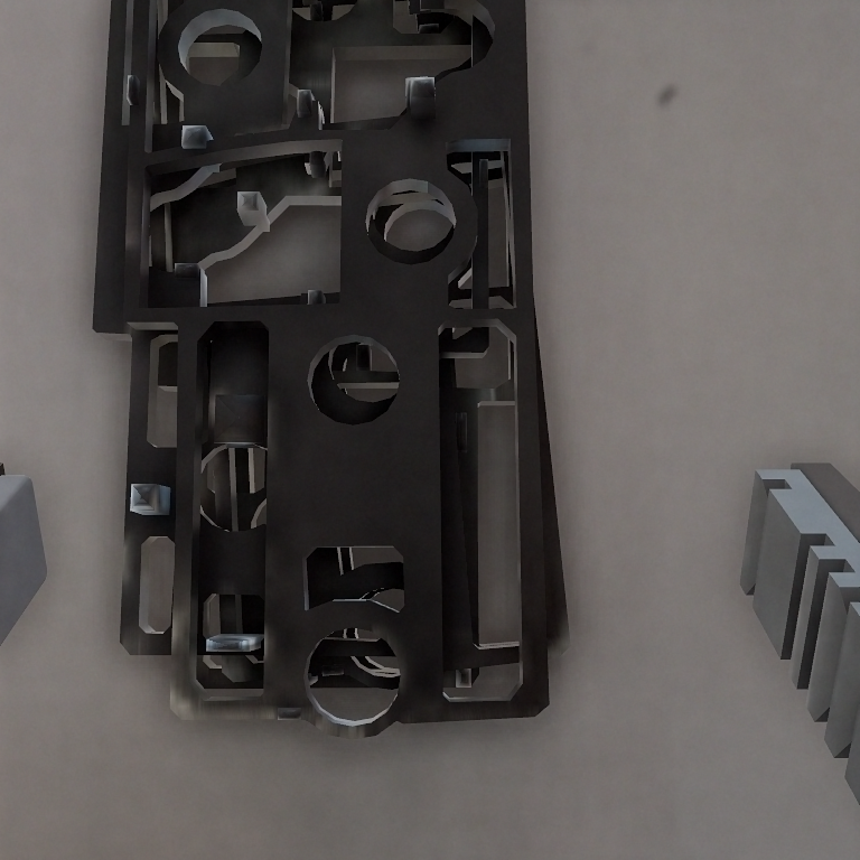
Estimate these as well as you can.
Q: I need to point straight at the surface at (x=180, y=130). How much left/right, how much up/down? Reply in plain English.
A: It needs 0.026 metres to the left and 0.032 metres up.
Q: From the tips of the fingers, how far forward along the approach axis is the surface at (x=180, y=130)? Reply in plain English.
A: 0.036 metres forward.
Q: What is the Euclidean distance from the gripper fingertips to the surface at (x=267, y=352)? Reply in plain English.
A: Approximately 0.029 metres.
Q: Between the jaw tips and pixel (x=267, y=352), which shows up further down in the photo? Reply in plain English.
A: The jaw tips are further down in the photo.
